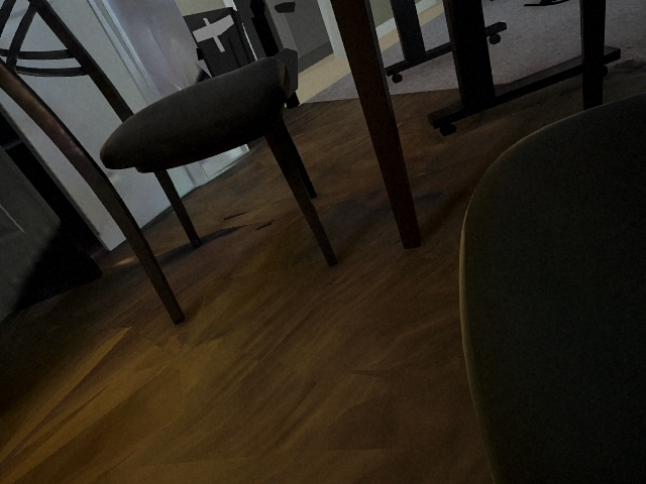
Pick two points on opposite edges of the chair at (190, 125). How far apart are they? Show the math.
Real span ≈ 52.7 cm
Opposite edges: (96, 195), (280, 60)
Apparent span = √((280 - 96)² + (195 - 60)²) = 228 px
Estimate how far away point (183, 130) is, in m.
0.88
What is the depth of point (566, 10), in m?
2.18
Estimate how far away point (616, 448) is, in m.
0.13
